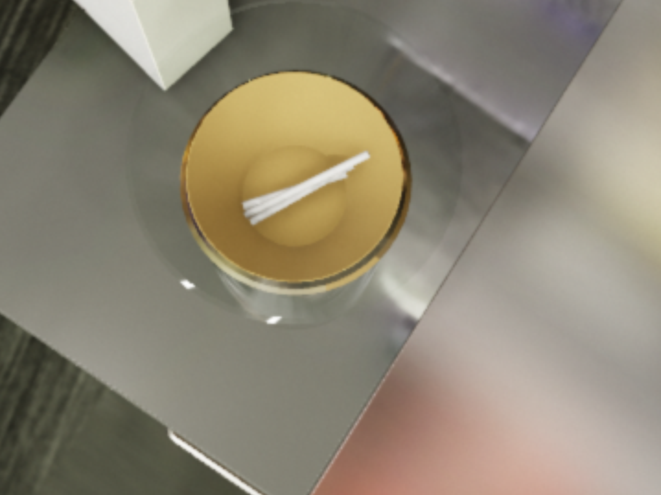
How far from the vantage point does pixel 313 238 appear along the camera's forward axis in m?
0.520

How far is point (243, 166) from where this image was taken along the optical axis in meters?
0.520

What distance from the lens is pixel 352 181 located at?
1.705ft

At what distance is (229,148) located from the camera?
507 millimetres

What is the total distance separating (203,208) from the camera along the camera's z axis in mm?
487

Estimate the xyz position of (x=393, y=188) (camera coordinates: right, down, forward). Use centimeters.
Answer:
(2.9, -2.7, 48.8)

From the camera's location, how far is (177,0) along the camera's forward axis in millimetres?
594

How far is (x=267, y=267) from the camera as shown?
485 mm

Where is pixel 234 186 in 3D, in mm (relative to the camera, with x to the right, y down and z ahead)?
(-47, -30, 517)

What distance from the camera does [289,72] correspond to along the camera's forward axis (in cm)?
49.1

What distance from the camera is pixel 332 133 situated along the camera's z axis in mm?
515

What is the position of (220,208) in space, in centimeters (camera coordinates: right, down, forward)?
(-5.3, -1.8, 50.0)
